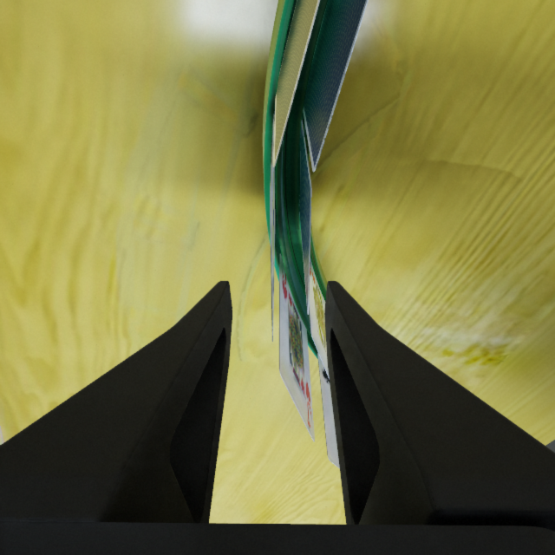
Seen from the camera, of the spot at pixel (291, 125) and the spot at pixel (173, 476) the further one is the spot at pixel (291, 125).
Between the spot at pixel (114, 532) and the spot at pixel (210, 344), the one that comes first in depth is the spot at pixel (114, 532).
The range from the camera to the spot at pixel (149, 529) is 4.1cm.
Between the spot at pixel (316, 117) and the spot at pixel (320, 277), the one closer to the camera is the spot at pixel (316, 117).
